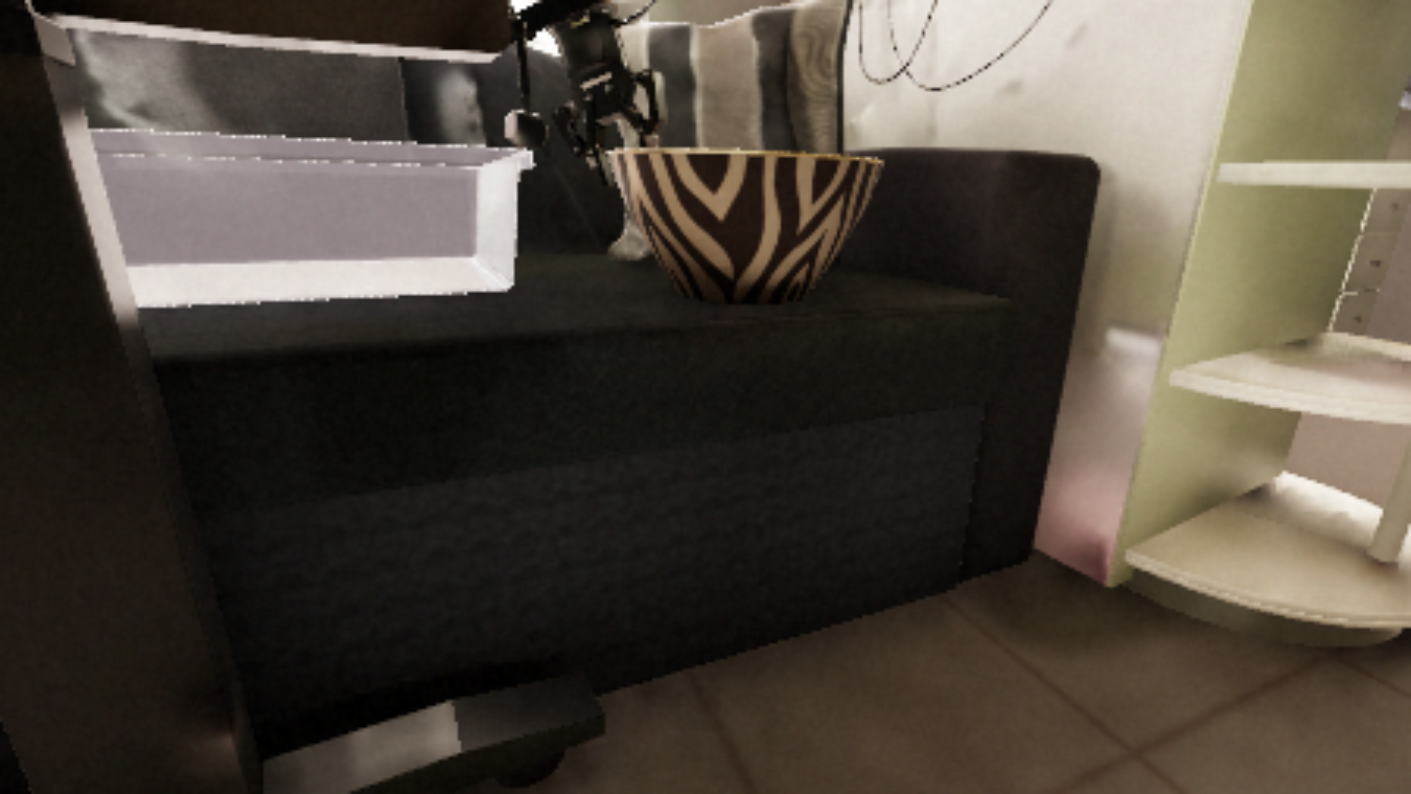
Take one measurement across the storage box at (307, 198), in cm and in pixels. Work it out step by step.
Real size: about 15.7 cm
Edge pixels: (303, 301), (310, 138)
Size in pixels = sqrt((310 - 303)^2 + (301 - 138)^2) = 163 px
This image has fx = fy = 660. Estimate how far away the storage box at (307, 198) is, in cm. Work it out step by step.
Depth = focal length * real size / size in pixels = 660 * 15.7 / 163 = 63.6 cm
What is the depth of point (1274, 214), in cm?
91.3
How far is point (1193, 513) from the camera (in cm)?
106.5
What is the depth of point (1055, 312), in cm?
90.4
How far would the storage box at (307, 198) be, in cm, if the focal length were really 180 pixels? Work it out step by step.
Depth = focal length * real size / size in pixels = 180 * 15.7 / 163 = 17.3 cm
